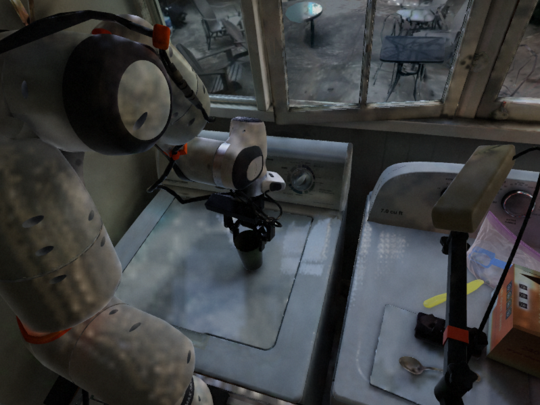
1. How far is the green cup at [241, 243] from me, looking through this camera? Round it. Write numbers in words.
Ninety-four centimetres
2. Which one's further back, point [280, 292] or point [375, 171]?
Point [375, 171]
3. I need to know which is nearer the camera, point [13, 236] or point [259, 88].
Point [13, 236]
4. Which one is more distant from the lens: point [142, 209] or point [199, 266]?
Point [142, 209]
